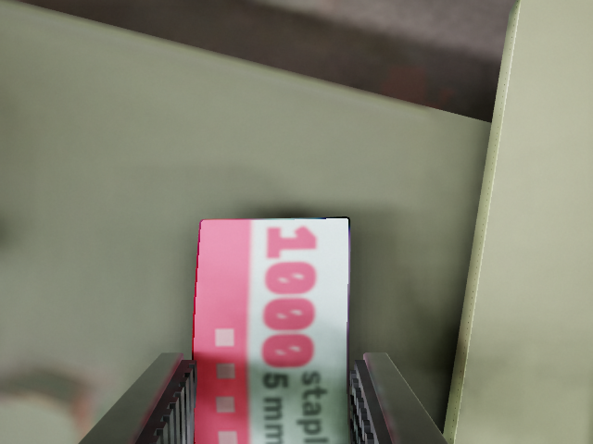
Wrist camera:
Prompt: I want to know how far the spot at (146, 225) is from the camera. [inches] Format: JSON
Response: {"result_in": 5.3}

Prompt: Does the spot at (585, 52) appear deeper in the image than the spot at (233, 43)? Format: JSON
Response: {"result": false}

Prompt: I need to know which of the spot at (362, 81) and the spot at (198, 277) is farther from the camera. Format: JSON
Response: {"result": "spot at (362, 81)"}

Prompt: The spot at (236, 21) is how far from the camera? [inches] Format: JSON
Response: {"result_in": 41.1}

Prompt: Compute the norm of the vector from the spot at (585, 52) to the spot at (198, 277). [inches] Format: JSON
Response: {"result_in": 4.6}

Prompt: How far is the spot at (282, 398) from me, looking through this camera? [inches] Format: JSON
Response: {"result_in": 4.2}

